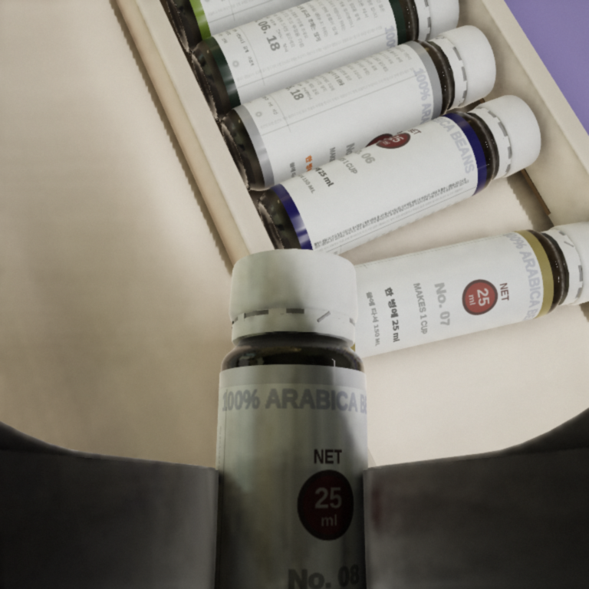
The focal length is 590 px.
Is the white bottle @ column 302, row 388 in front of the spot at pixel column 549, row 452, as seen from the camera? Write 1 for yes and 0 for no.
0
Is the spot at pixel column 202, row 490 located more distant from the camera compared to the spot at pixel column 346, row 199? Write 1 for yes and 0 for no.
0
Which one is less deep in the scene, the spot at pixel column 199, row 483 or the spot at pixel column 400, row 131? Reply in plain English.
The nearer to the camera, of the spot at pixel column 199, row 483 and the spot at pixel column 400, row 131, is the spot at pixel column 199, row 483.
